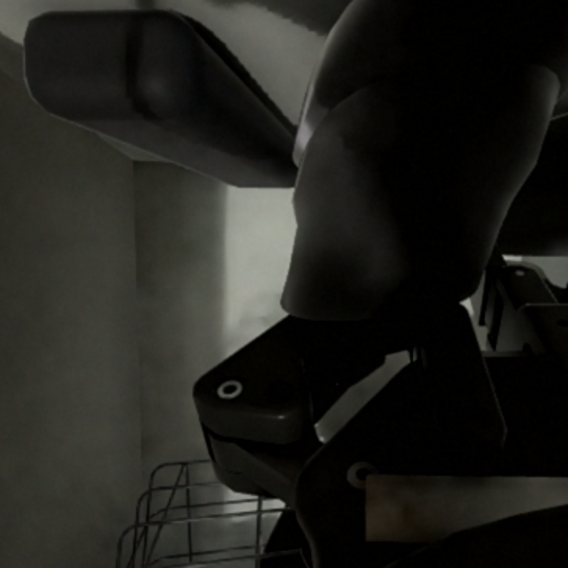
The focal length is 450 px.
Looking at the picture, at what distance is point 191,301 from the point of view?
15.64 inches

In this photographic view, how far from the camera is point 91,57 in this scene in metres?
0.138

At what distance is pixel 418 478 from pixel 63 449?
9.23 inches

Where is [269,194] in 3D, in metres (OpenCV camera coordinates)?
(-0.008, -0.075, 0.393)

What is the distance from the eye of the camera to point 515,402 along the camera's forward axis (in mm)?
80

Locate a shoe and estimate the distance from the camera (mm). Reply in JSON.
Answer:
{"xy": [470, 83], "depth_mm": 68}

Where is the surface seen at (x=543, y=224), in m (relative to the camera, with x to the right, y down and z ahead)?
(0.137, -0.031, 0.216)

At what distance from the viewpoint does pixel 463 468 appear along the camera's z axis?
6.9 centimetres

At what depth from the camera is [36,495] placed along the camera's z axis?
0.227 m

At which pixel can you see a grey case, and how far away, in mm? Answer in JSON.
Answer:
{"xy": [107, 91], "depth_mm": 139}

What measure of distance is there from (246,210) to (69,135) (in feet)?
0.497

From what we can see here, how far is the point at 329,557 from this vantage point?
0.206 ft

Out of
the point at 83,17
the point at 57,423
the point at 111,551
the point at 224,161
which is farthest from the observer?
the point at 111,551

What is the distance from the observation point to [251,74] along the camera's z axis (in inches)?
7.24

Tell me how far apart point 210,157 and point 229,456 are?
14.0 centimetres

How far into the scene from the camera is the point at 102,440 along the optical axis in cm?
31.3

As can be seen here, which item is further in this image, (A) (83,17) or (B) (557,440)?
(A) (83,17)

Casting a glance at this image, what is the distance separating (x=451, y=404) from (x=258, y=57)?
14.3 centimetres

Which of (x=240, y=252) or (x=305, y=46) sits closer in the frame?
(x=305, y=46)
